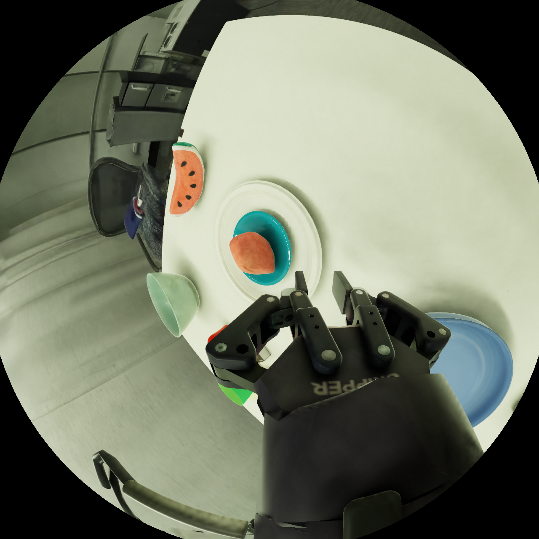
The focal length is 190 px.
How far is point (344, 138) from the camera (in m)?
0.15
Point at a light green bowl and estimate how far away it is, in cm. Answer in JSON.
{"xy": [176, 316], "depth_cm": 35.5}
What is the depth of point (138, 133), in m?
1.04
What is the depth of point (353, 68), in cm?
10.5
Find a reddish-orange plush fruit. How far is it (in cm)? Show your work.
Position in the image: (254, 249)
Opposite edges: (244, 232), (260, 274)
Size in pixels = sqrt((260 - 244)^2 + (274 - 232)^2) = 45 px
True size: about 5.1 cm
Depth = focal length * true size / size in pixels = 190 * 5.1 / 45 = 21.5 cm
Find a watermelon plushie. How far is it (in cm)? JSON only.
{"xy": [185, 194], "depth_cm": 28.1}
